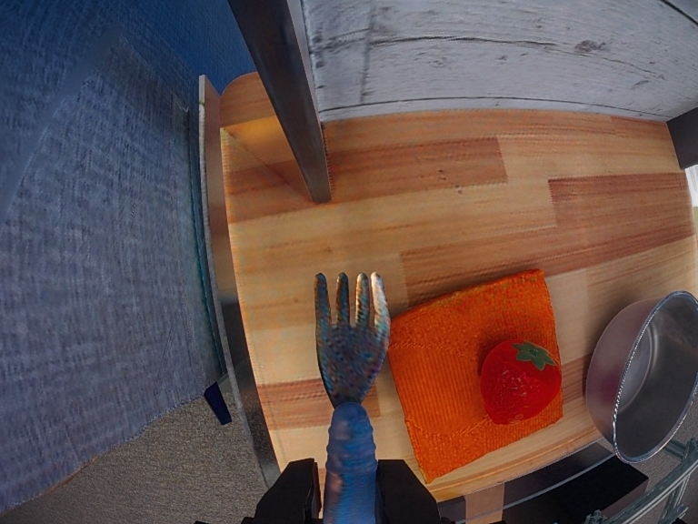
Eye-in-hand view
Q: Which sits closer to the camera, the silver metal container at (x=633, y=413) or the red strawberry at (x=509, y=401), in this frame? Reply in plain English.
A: The red strawberry is in front.
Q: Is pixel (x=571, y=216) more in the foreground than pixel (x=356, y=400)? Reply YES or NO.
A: NO.
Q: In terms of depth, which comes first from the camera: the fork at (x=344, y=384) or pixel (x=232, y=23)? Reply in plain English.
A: The fork at (x=344, y=384) is in front.
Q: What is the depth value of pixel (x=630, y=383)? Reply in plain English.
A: Approximately 161 mm.
